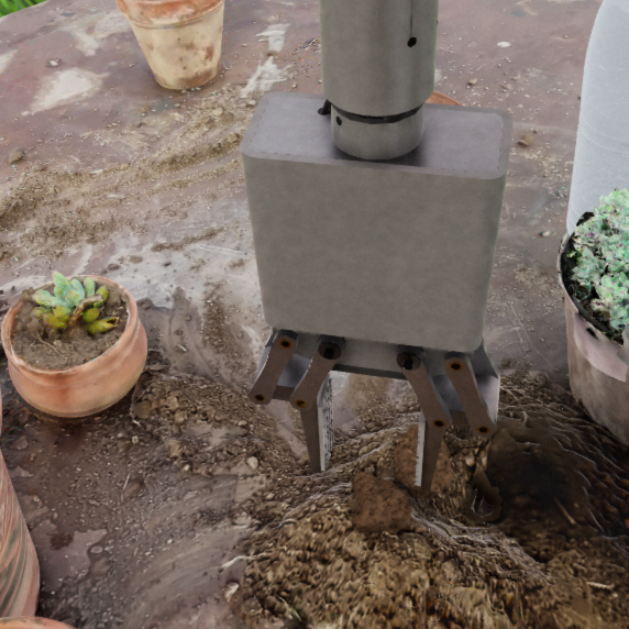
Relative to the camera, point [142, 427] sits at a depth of 24.8 inches.
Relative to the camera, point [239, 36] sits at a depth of 39.7 inches.
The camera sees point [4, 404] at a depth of 25.8 inches.
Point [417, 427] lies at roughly 22.3 inches from the camera.
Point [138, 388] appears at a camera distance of 25.6 inches.
